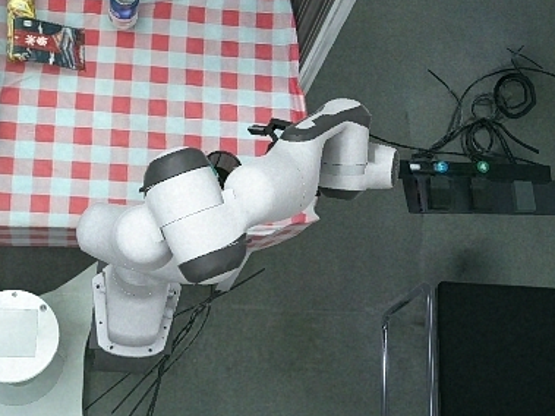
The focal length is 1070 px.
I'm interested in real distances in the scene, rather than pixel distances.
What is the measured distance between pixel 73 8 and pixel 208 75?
344 mm

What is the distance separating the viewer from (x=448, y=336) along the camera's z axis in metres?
2.655

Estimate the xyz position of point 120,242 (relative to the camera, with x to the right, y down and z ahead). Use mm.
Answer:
(-246, 54, 1693)

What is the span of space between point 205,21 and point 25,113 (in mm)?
473

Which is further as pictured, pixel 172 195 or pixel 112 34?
pixel 112 34

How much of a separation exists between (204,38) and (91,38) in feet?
0.848

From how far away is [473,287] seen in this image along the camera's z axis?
8.880 ft

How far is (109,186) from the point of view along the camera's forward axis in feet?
7.730

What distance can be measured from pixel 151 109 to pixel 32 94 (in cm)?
26.2

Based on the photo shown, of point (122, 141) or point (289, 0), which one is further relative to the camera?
point (289, 0)

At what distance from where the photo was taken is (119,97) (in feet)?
7.952

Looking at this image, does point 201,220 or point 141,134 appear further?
point 141,134

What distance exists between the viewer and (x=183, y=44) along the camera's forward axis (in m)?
2.492

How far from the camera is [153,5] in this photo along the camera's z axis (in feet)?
8.230

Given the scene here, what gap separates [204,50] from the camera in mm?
2497

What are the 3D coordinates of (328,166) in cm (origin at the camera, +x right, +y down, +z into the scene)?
(9.3, -7.5, 193.4)

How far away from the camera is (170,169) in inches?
64.32

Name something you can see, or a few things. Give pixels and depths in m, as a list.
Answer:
- gold snack bag (24,3): 2.424 m
